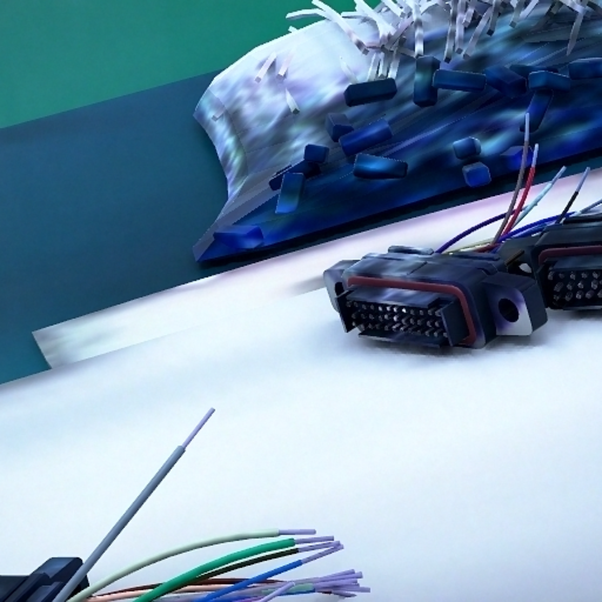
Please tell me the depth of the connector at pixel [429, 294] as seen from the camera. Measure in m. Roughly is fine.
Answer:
roughly 0.73 m
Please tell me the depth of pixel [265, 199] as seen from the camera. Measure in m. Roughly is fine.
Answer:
roughly 1.05 m
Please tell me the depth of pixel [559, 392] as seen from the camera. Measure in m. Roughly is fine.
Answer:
roughly 0.68 m
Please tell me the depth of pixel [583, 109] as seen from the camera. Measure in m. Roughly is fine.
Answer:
roughly 1.06 m
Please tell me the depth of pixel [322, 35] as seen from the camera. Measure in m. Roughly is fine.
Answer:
roughly 1.23 m
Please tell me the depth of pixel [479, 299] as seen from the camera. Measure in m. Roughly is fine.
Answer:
roughly 0.72 m
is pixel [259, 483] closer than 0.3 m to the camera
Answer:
no
